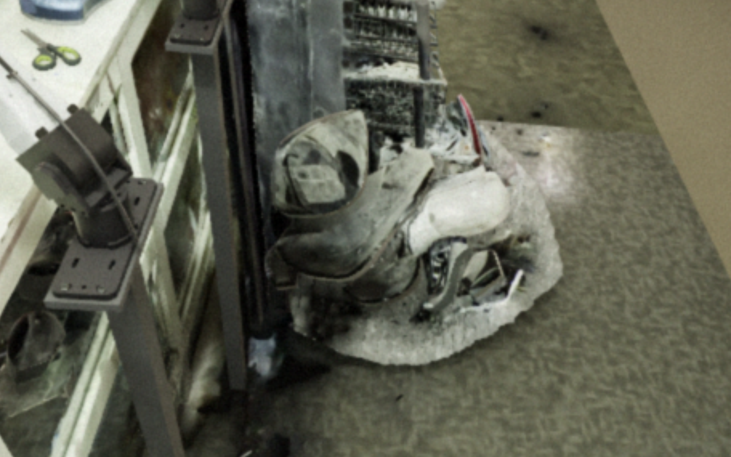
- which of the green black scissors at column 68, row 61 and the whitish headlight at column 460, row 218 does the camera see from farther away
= whitish headlight
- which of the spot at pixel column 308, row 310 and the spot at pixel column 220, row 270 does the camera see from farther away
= spot at pixel column 308, row 310
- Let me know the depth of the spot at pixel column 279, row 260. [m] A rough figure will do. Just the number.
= 1.8
